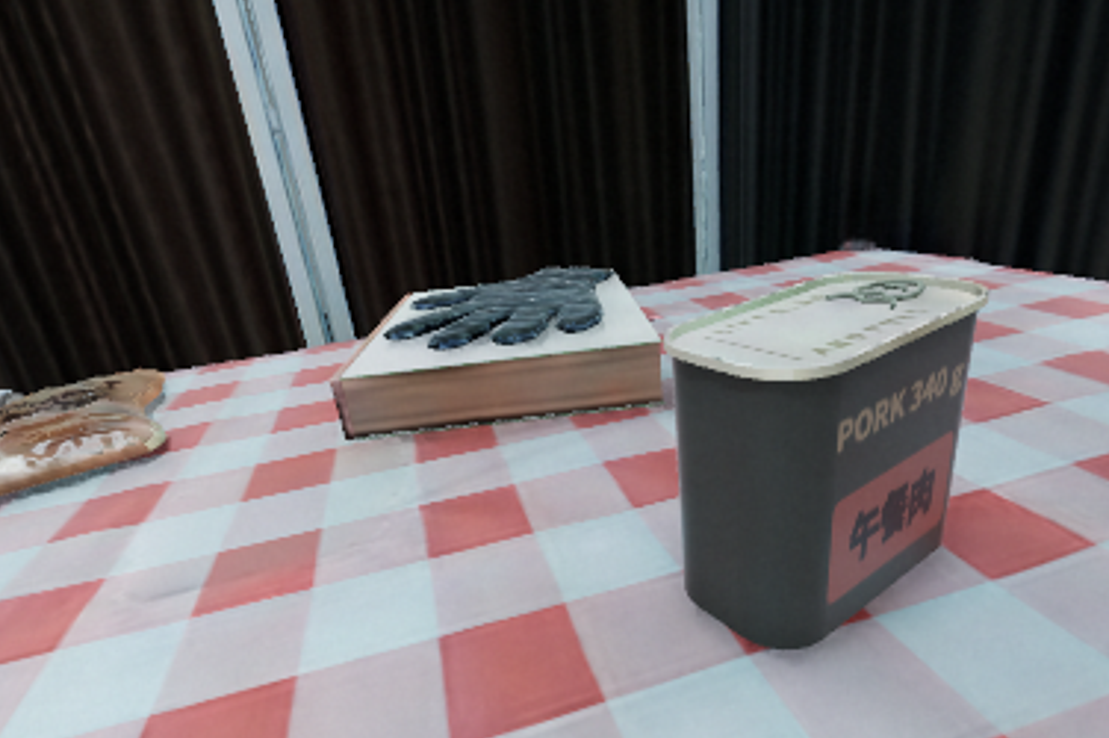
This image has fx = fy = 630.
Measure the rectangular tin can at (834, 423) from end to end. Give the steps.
True size ≈ 10.5 cm
Opposite edges: (822, 277), (850, 616)
Size in pixels = √((850 − 822)² + (616 − 277)²) = 340 px
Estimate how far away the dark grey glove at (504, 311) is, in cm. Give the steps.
True size ≈ 13.2 cm
Opposite edges: (383, 334), (595, 294)
Size in pixels = √((595 − 383)² + (334 − 294)²) = 216 px
Distance from the camera = focal length × true size ÷ size in pixels = 630 × 13.2 ÷ 216 = 38.5 cm
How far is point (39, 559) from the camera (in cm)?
26.0
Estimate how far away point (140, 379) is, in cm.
43.9
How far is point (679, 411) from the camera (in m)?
0.168
